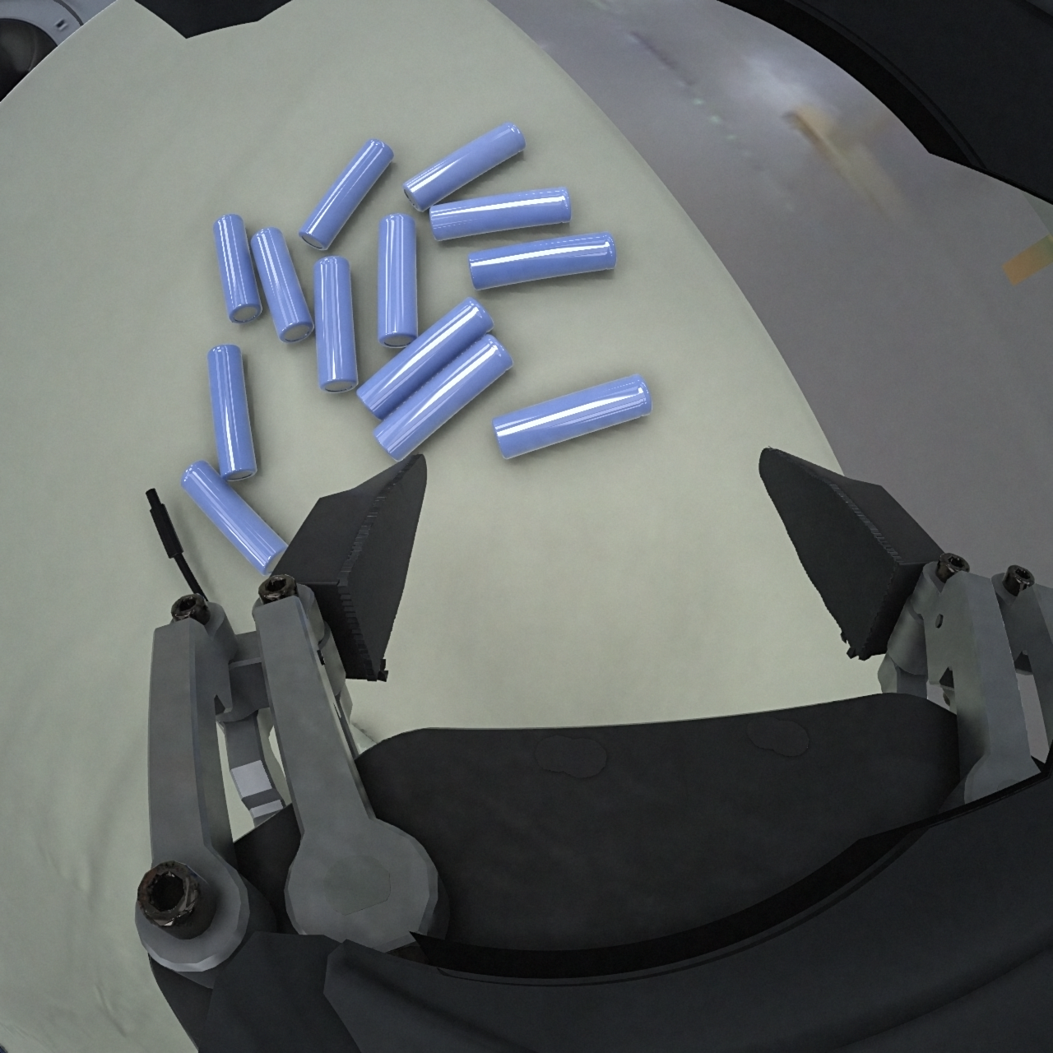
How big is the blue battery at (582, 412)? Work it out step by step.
Real span: about 6.5 cm
Endpoints: (497, 439), (649, 391)
Span in pixels = sqrt((649 - 497)^2 + (439 - 391)^2) = 159 px
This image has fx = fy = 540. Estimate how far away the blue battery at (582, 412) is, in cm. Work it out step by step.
Depth = focal length * real span / span in pixels = 540 * 6.5 / 159 = 22.1 cm
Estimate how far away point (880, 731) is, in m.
0.044
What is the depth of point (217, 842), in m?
0.033
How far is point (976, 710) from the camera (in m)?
0.038
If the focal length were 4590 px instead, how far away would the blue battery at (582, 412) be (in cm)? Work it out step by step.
Depth = focal length * real span / span in pixels = 4590 * 6.5 / 159 = 187.6 cm
